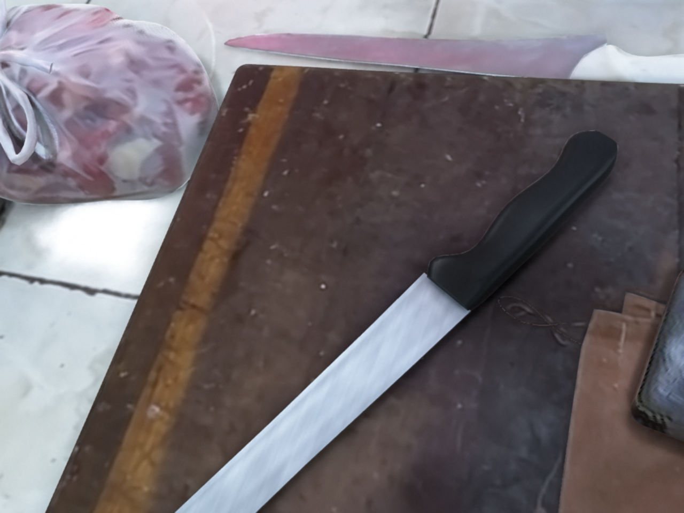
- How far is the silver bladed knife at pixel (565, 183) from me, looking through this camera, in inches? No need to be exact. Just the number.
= 14
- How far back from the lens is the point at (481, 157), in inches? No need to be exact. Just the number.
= 16
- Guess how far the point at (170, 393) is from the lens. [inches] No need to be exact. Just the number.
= 14
